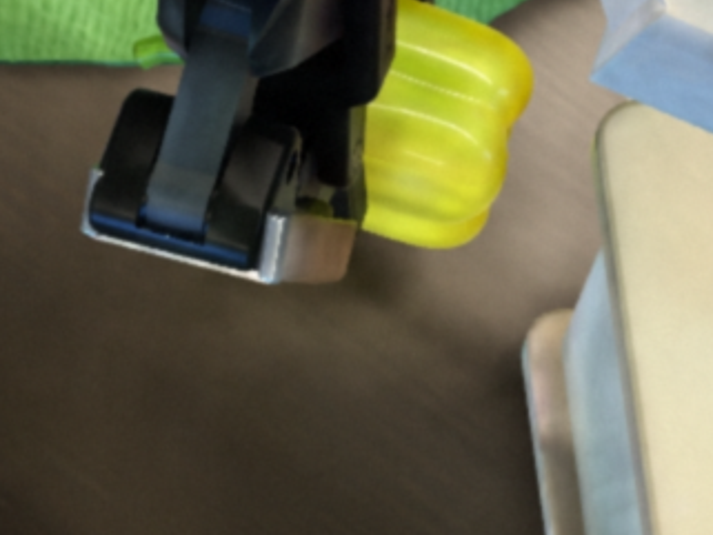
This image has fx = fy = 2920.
Question: Camera-to-spot at (3, 94) range, in cm? Roughly is fine.
Answer: 58 cm

Question: How long would a straight line from the spot at (631, 52) to the spot at (18, 185) be, in cm? Roughly is fine.
Answer: 25 cm

Question: What's the distance to the spot at (516, 140) from the camera position, in cm? Roughly is fine.
Answer: 58 cm

Question: Distance of the spot at (252, 449) from the lens, in cm? Roughly is fine.
Answer: 56 cm

Question: Give me the depth of the spot at (300, 307). In cm, please. Roughly is fine.
Answer: 57 cm

